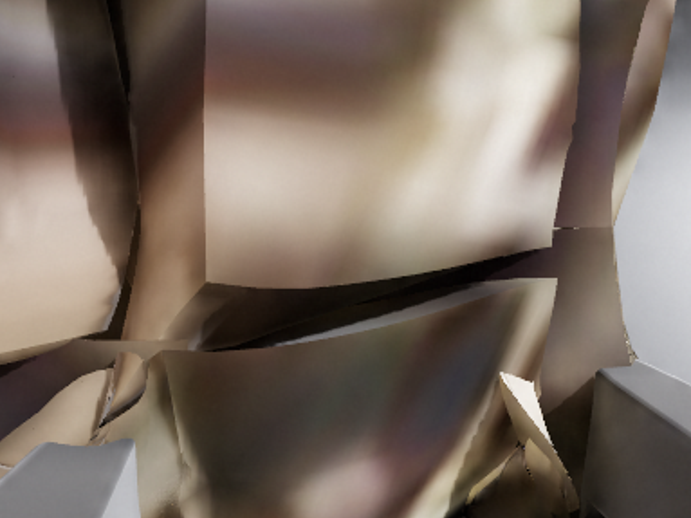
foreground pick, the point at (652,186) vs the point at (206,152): The point at (206,152).
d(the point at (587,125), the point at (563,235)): 0.8cm.
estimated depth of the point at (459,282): 10.2cm.
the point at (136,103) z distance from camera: 9.7cm.
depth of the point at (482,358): 9.9cm.
